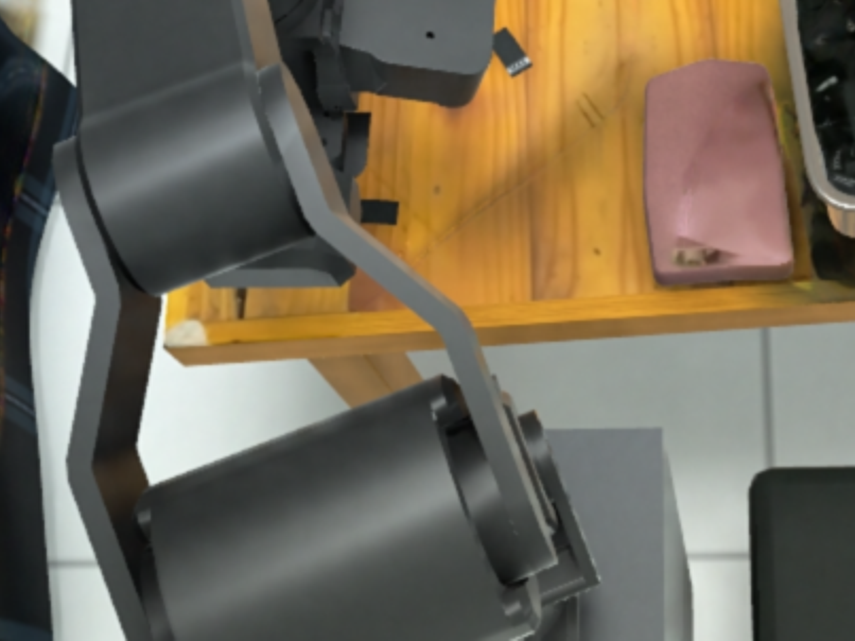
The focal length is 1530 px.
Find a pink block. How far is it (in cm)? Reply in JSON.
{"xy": [703, 134], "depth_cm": 72.6}
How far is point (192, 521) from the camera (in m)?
0.30
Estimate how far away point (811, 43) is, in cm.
71.4
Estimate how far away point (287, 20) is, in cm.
53.7
